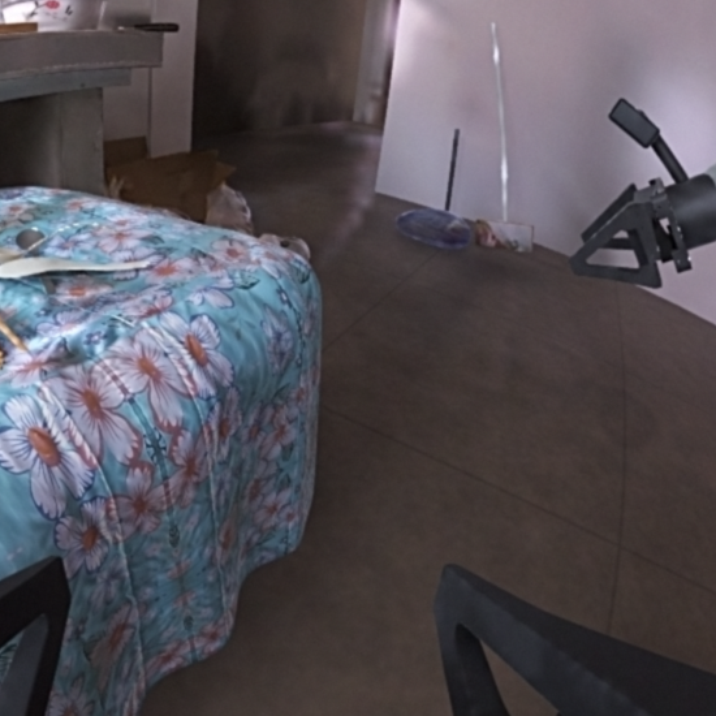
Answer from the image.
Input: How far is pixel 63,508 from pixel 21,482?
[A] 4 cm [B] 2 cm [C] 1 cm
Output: A
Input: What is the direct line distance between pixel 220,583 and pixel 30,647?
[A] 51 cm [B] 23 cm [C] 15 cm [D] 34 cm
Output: A
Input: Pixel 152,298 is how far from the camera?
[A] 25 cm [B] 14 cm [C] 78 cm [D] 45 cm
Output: D
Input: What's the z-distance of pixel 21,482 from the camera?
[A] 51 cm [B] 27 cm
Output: B
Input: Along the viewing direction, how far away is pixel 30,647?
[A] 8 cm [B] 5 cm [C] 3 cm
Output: A
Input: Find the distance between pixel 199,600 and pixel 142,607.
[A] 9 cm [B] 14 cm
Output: A
